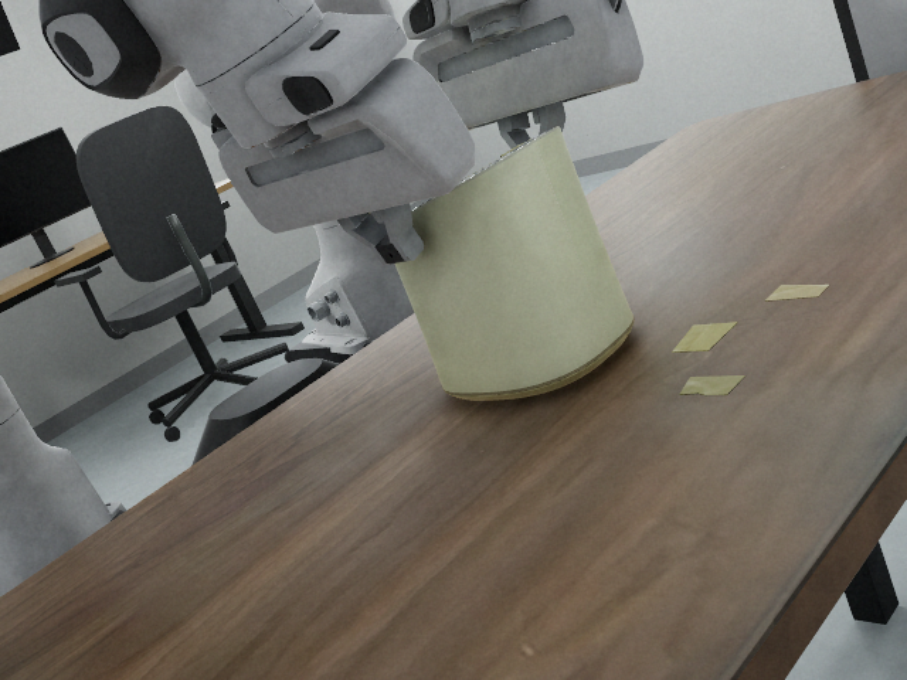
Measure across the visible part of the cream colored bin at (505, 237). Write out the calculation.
Physical size: about 15.1 cm
Edge pixels: (469, 175), (550, 383)
Apparent size = sqrt((550 - 469)^2 + (383 - 175)^2) = 223 px
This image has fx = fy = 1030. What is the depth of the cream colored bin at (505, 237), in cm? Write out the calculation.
Distance from the camera = focal length * physical size / apparent size = 1030 * 15.1 / 223 = 69.7 cm
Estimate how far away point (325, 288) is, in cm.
121.4
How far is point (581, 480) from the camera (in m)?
0.574
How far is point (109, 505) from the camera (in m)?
1.003
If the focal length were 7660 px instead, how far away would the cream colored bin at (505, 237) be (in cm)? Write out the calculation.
Distance from the camera = focal length * physical size / apparent size = 7660 * 15.1 / 223 = 518.7 cm
